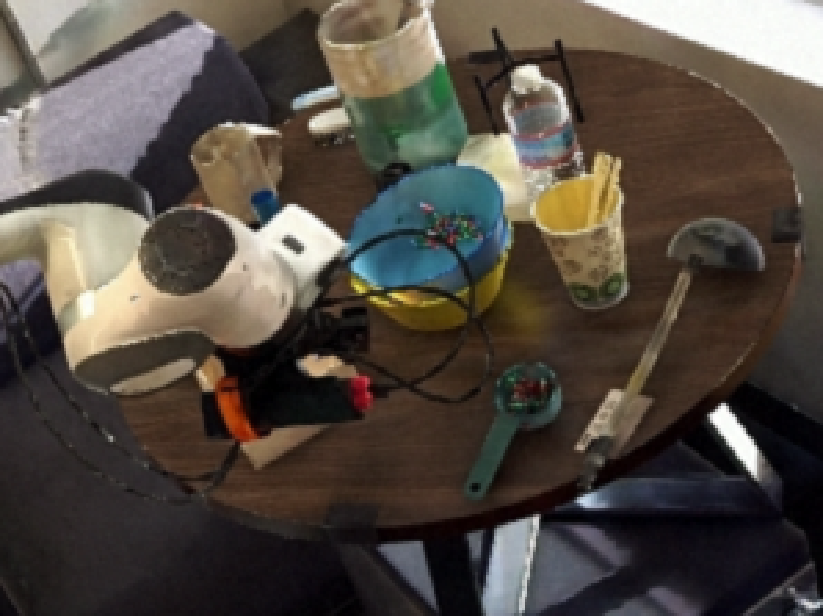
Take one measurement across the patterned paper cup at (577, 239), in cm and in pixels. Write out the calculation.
Real span ≈ 13.2 cm
Endpoints: (573, 177), (583, 308)
Span in the image = √((583 − 573)² + (308 − 177)²) = 131 px
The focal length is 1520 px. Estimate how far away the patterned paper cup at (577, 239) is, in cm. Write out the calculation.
Depth = focal length × real span / span in the image = 1520 × 13.2 / 131 = 153.2 cm
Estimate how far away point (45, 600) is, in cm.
242.2
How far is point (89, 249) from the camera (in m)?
1.178
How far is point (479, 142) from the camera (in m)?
1.774
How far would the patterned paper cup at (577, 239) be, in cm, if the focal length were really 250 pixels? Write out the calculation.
Depth = focal length × real span / span in the image = 250 × 13.2 / 131 = 25.2 cm
